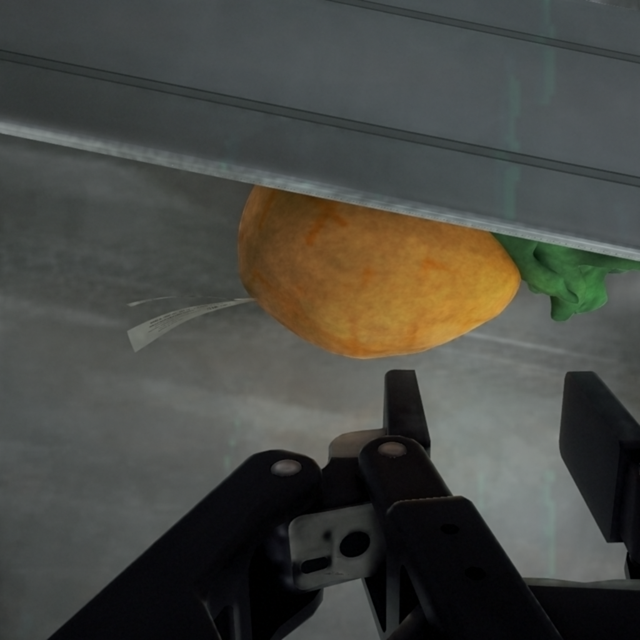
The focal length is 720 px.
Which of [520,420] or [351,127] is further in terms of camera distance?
[520,420]

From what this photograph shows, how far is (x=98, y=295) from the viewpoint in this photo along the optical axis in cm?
33.6

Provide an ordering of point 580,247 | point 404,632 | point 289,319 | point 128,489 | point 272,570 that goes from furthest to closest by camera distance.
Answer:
point 128,489, point 289,319, point 580,247, point 272,570, point 404,632

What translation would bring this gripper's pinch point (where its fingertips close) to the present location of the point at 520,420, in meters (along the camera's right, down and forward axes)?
(0.053, 0.025, 0.159)

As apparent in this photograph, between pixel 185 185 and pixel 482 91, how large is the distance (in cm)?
14.3

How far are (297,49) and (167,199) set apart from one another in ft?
0.423

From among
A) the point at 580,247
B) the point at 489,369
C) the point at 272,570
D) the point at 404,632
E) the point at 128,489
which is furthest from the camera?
the point at 489,369

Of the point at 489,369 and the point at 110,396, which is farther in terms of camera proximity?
the point at 489,369

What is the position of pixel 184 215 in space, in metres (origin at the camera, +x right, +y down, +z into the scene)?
(-0.057, -0.044, 0.304)

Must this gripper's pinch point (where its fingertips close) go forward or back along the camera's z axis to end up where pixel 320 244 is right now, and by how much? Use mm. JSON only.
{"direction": "forward", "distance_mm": 49}

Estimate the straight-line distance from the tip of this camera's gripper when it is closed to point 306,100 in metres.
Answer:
0.085

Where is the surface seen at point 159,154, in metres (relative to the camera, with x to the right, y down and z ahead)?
(-0.036, -0.037, 0.159)

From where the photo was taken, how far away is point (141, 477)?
29.4 centimetres

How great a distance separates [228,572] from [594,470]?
0.271ft

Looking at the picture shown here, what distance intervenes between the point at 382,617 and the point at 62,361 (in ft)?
0.782

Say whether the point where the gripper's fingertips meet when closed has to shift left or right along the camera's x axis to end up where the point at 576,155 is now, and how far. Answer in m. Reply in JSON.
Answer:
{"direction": "right", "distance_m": 0.023}

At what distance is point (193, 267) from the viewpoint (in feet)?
1.087

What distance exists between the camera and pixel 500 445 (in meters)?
0.321

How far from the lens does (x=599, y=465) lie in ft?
0.465

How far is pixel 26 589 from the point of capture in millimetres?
268

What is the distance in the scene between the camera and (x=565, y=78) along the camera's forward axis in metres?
0.190

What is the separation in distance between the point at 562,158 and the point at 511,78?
29 millimetres

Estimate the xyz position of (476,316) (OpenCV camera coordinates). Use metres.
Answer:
(0.051, -0.001, 0.233)

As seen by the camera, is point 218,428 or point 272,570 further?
point 218,428

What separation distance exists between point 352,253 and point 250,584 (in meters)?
0.115

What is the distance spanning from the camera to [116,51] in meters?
0.174

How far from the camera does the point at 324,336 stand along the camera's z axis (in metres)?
0.235
